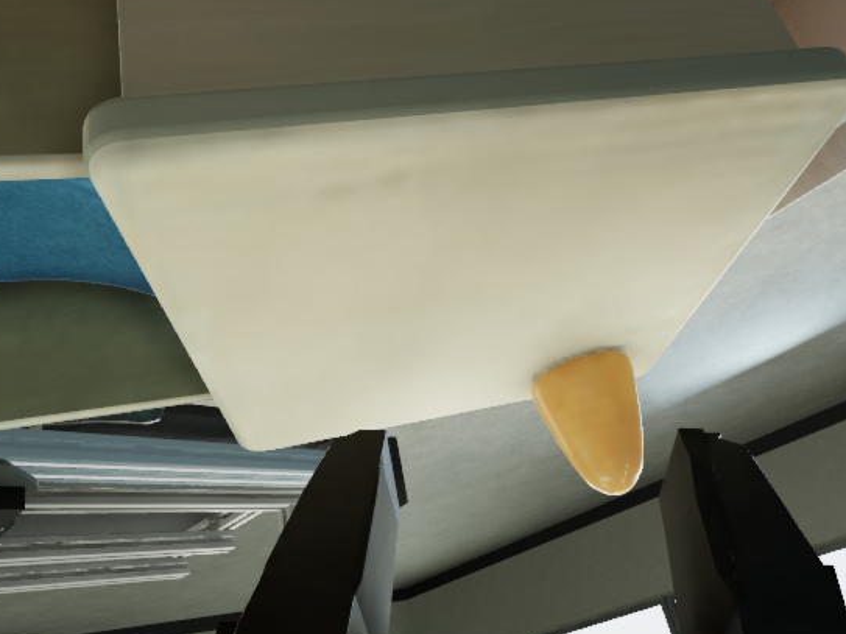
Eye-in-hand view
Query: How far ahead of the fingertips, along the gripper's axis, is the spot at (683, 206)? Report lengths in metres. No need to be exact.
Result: Around 0.06m.
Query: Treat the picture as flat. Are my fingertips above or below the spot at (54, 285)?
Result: Below.
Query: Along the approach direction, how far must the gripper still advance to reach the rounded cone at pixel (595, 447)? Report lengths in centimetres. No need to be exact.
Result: Around 6cm.
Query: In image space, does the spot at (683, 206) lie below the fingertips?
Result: No.
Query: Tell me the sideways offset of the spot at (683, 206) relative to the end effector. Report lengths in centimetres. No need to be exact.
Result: 4cm to the right.
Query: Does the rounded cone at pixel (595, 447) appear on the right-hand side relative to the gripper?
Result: Yes.
